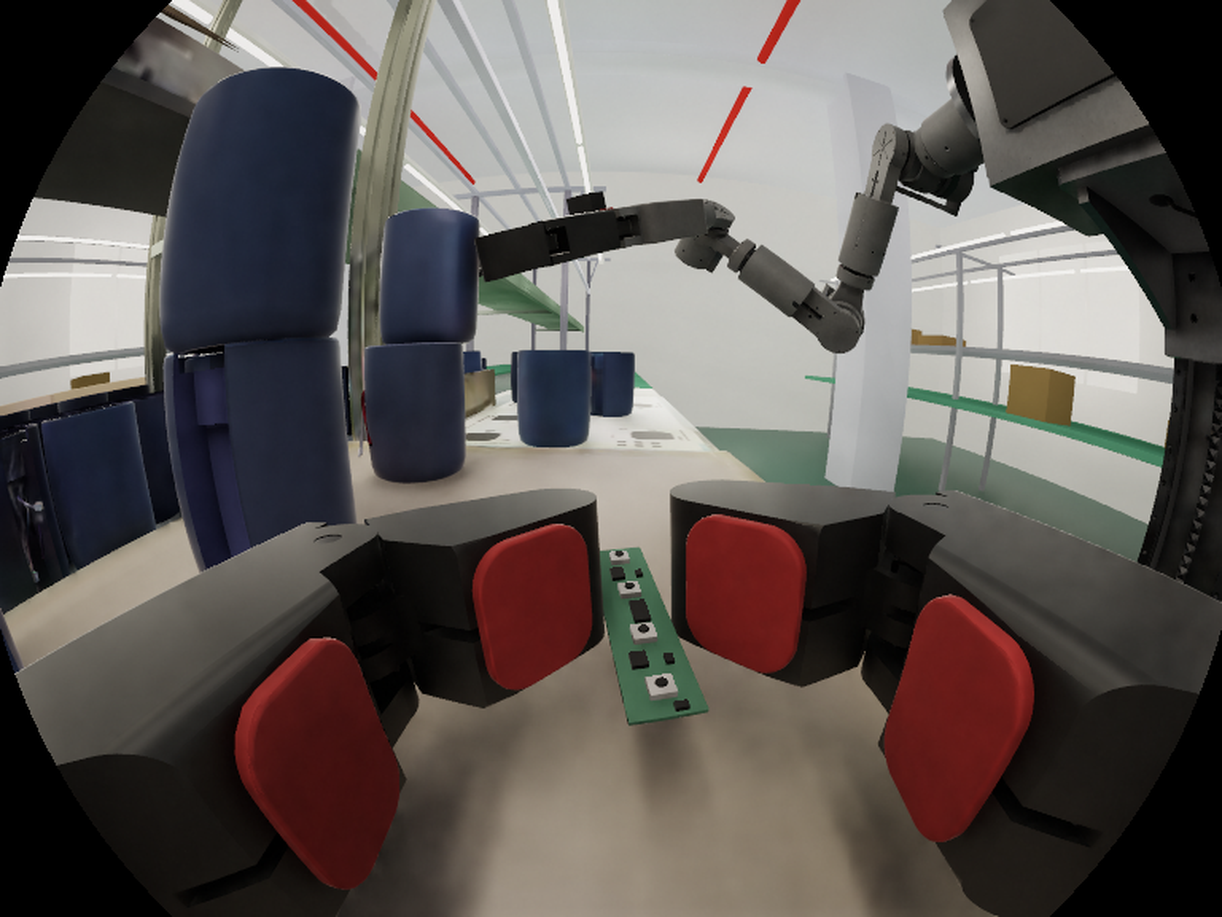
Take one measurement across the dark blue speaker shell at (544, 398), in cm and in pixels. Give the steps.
Real span ≈ 8.6 cm
Edges: (517, 398), (590, 398)
Span in the image = 590 - 517 = 73 px
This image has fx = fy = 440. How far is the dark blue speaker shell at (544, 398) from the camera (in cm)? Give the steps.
Depth = focal length × real span / span in the image = 440 × 8.6 / 73 = 51.8 cm
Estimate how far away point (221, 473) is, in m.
0.131
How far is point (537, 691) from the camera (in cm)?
12.6
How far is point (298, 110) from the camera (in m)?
0.097
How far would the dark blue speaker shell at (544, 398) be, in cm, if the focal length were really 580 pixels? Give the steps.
Depth = focal length × real span / span in the image = 580 × 8.6 / 73 = 68.3 cm
